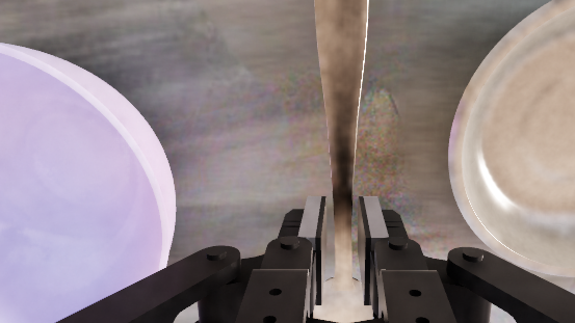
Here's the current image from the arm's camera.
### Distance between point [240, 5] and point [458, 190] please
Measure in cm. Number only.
14.1

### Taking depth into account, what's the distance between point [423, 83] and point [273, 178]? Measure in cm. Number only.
9.8

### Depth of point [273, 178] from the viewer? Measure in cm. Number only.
25.6

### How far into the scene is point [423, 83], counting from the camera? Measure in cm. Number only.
22.6

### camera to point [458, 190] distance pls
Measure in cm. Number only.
20.9

